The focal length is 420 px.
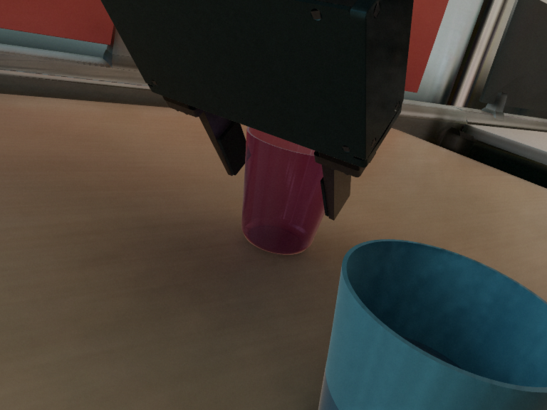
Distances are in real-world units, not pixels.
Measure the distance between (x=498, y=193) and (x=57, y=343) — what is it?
0.611m

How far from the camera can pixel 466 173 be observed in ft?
2.281

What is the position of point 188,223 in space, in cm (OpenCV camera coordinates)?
(-6.7, 1.4, 32.7)

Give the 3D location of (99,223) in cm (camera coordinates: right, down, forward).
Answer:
(-12.5, 1.3, 29.7)

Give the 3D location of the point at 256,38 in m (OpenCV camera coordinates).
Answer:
(-0.007, -0.070, 0.174)

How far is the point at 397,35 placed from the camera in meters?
0.170

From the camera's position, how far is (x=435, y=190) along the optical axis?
1.842 feet

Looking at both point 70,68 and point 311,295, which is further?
point 70,68

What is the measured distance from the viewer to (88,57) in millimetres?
669

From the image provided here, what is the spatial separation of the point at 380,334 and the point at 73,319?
0.160m

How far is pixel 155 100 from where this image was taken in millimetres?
699

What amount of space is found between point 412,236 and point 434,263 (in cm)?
23.1

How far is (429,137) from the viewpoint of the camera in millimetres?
1148

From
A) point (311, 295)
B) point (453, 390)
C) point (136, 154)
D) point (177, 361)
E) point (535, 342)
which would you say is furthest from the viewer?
point (136, 154)

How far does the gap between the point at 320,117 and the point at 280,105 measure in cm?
2.2

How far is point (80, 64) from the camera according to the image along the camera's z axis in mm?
630

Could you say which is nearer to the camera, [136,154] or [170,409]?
[170,409]

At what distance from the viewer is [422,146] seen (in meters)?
0.838

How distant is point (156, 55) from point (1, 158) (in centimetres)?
22.4

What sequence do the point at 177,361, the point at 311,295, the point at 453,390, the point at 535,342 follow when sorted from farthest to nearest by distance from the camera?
the point at 311,295, the point at 177,361, the point at 535,342, the point at 453,390

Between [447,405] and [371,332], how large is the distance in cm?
2.6

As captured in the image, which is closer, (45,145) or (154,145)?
(45,145)

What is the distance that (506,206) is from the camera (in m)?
0.564
